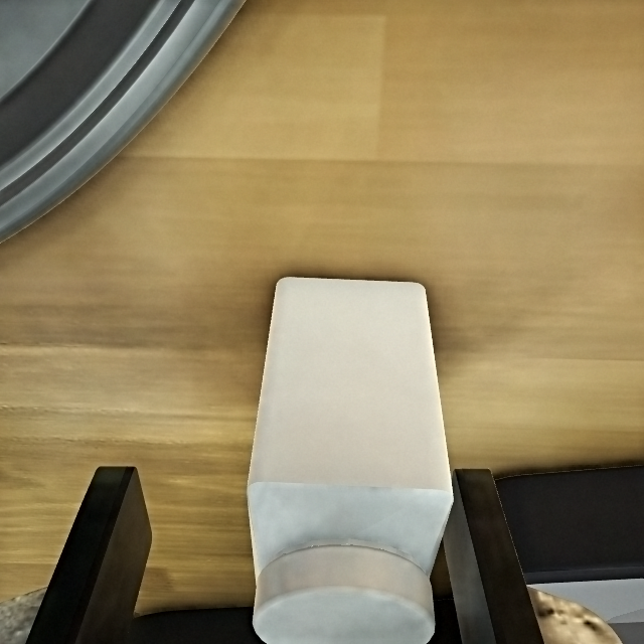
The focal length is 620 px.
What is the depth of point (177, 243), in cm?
13.5
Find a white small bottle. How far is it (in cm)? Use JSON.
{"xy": [393, 490], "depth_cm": 9.9}
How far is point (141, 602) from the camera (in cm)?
26.0
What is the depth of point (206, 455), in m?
0.187
